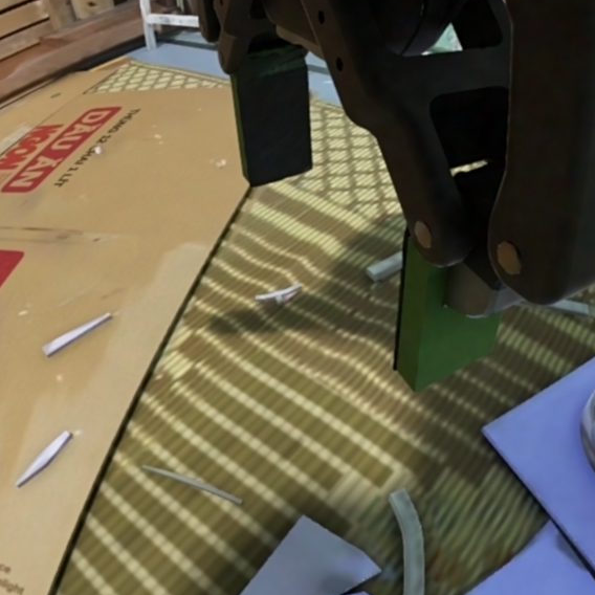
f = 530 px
In terms of distance to the camera, between the surface at 223,152 and the surface at 41,578 the larger belongs to the surface at 223,152.
The depth at the surface at 553,462 is 25.7 centimetres.
The 3D distance between the surface at 553,462 and the surface at 41,578 comes to 28.5 centimetres.
In this photo, of the surface at 481,25 and the surface at 61,546, the one closer to the camera is the surface at 481,25.
